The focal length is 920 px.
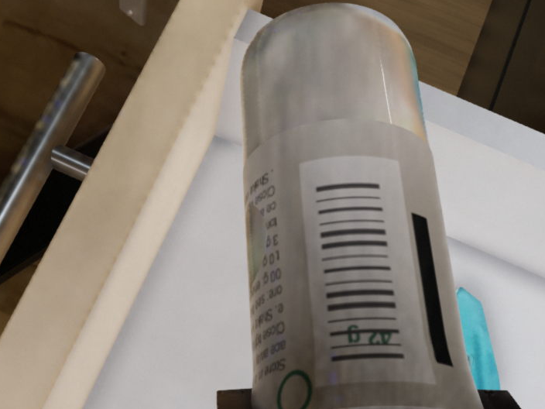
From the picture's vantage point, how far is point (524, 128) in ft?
0.953

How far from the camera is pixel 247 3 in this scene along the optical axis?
28.5 centimetres

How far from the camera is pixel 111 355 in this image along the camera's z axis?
319mm

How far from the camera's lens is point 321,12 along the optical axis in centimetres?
17.9

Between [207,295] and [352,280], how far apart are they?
0.609 ft

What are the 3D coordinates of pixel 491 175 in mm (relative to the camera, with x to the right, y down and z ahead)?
(71, -9, 301)

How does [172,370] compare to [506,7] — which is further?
[506,7]

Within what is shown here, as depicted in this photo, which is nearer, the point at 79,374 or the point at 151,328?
the point at 79,374

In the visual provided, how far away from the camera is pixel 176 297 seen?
33.0 cm

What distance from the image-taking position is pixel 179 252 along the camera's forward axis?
33.6 cm

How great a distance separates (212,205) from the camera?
0.344m

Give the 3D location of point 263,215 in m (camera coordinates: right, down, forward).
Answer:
(-0.002, 0.002, 0.166)

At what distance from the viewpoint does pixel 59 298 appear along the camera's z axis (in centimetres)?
23.7

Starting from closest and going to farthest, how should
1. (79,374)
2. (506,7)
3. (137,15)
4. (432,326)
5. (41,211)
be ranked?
(432,326), (79,374), (137,15), (41,211), (506,7)

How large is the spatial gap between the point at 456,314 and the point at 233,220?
0.191m

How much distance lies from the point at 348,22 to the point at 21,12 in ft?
3.540

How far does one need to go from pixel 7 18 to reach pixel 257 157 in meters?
1.081
